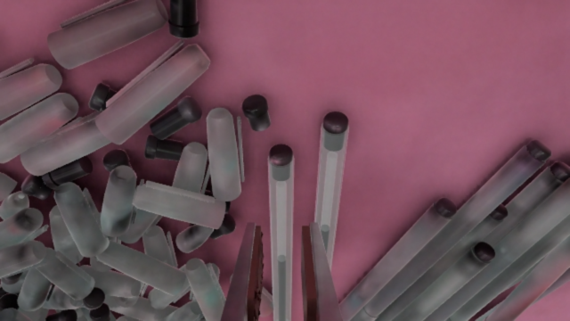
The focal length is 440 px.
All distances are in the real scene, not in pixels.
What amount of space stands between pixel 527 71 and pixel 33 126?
0.526 feet

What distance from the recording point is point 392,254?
20.1 centimetres

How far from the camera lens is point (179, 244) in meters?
0.172

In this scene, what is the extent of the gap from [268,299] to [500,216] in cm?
11.5

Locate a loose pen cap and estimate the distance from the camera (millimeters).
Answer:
(173,78), 126 millimeters

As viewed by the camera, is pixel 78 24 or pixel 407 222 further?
pixel 407 222

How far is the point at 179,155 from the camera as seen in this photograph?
0.494 feet

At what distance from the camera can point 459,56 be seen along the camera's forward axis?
141 mm

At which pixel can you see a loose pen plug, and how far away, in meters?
(175, 117), 0.140 meters

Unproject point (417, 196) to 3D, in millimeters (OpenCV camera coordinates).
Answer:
(56, 15, 184)

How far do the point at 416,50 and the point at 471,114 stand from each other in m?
0.037

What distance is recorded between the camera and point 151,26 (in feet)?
0.385

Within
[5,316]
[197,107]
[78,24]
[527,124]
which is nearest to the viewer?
[78,24]

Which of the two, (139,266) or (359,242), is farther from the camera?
(359,242)

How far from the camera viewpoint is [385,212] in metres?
0.190

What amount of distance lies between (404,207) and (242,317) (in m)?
0.095

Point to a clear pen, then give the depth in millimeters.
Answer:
(281, 191), 162 millimeters

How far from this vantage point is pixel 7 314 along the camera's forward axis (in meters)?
0.185

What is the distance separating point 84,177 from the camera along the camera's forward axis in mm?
164

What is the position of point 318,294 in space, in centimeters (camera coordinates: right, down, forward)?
(1.0, 4.0, 13.0)
